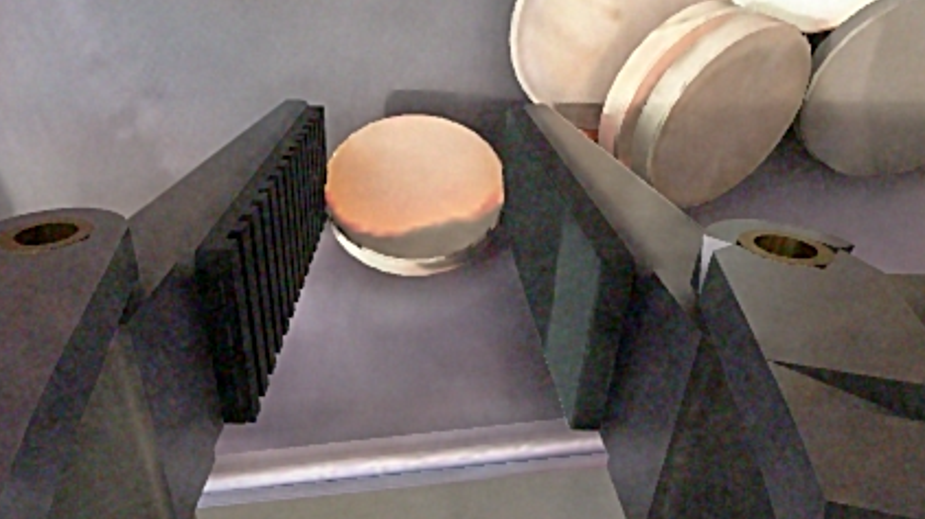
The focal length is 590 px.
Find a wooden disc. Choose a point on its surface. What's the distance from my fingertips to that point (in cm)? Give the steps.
Where the fingertips would meet: at (415, 160), depth: about 11.1 cm
Wooden disc: at (428, 178), depth: about 11.2 cm
Ahead = object depth - fingertip depth = 11.2 - 11.1 = 0.1 cm
Right of the fingertips: about 0.3 cm
Down from the fingertips: about 0.3 cm
Straight-line distance = sqrt(ahead^2 + right^2 + down^2) = sqrt(0.1^2 + 0.3^2 + 0.3^2) = 0.4 cm
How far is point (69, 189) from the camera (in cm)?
12.9
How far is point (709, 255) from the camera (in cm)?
4.3
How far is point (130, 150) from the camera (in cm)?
12.6
